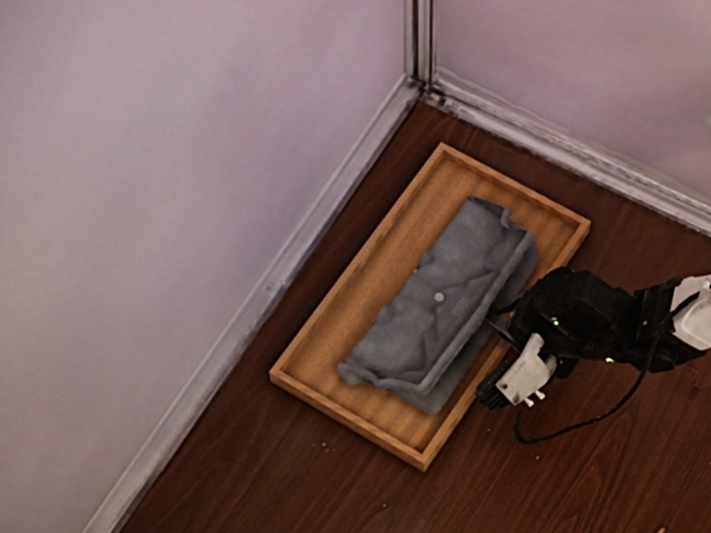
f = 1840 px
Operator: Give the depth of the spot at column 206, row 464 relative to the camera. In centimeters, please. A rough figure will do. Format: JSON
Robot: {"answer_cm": 208}
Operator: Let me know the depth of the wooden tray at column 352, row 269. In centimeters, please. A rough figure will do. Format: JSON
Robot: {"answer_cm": 217}
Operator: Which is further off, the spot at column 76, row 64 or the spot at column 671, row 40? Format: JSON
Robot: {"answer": "spot at column 671, row 40"}
